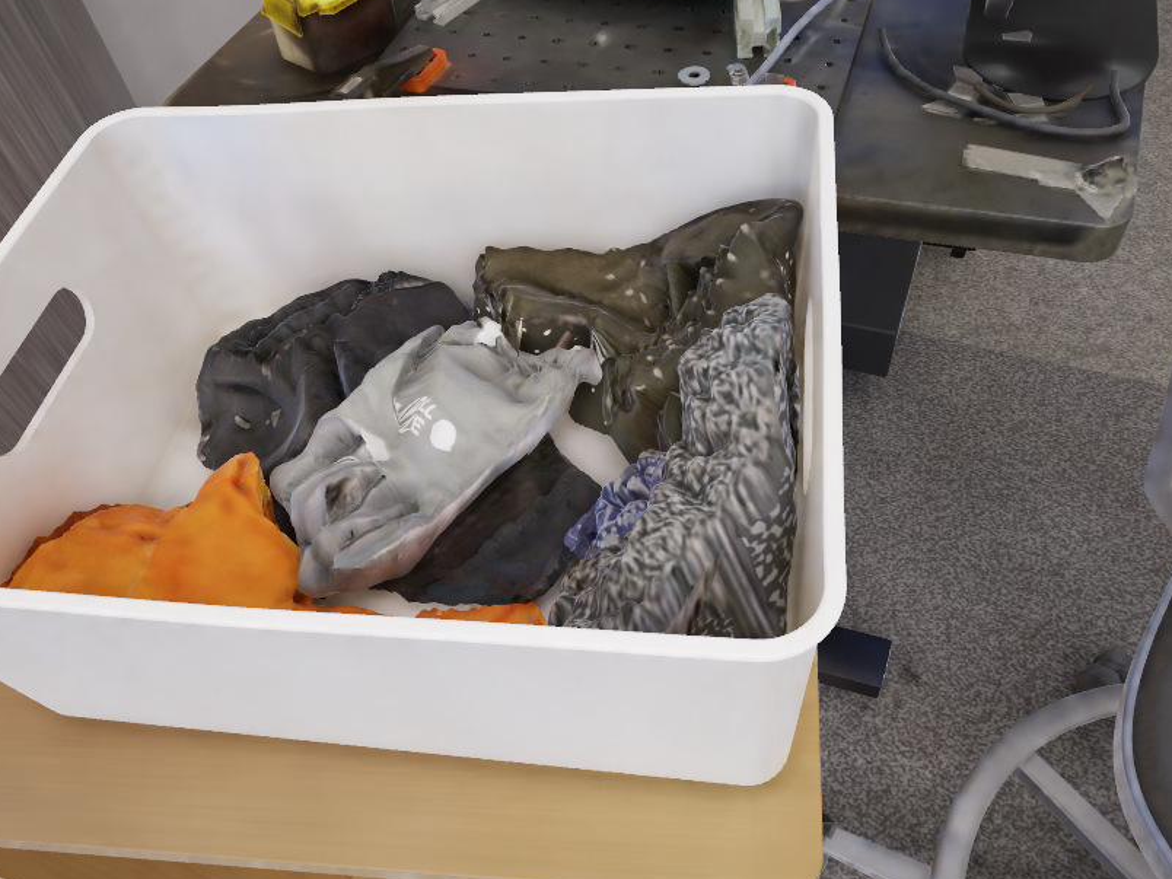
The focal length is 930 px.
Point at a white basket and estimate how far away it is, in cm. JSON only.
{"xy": [155, 191], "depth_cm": 52.9}
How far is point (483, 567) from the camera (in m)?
0.474
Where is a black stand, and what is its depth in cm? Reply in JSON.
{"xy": [1070, 16], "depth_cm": 58.1}
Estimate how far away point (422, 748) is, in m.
0.413
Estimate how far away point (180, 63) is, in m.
1.115
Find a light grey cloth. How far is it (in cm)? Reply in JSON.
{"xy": [400, 503], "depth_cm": 46.2}
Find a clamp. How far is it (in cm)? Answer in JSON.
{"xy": [398, 67], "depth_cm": 57.4}
